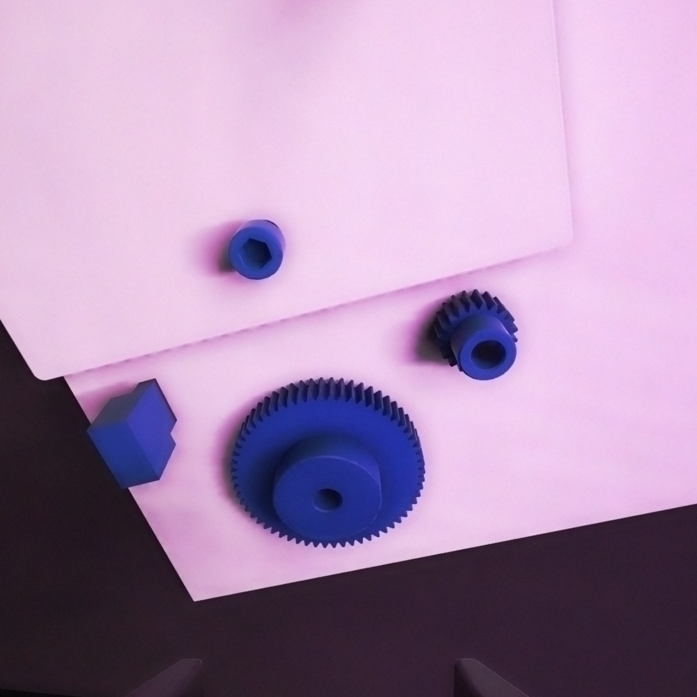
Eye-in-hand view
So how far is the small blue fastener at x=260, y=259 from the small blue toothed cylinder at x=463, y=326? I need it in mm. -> About 57 millimetres, straight-line.
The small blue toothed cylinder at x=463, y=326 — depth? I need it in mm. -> Its depth is about 140 millimetres.
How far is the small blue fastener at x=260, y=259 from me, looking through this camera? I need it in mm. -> 120 millimetres, roughly.
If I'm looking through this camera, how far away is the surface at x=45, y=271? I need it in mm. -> 131 millimetres, roughly.
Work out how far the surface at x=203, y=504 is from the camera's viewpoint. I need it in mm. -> Estimated at 185 millimetres.
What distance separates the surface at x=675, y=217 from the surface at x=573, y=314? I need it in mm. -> Roughly 36 millimetres.
